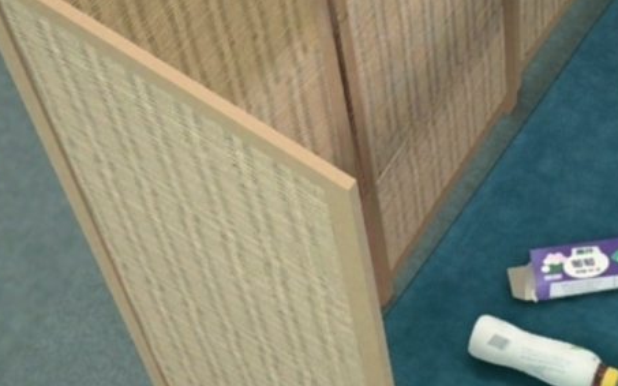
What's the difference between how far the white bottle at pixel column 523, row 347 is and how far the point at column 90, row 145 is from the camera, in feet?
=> 1.4 ft
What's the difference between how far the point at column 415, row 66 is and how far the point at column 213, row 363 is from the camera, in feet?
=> 1.5 ft
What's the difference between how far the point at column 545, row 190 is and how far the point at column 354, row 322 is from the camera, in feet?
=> 2.4 ft
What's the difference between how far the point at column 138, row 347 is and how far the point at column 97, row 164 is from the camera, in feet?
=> 1.8 ft
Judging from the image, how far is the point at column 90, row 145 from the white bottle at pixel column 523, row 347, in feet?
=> 2.5 ft
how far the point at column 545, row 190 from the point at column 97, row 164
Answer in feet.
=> 2.7 ft
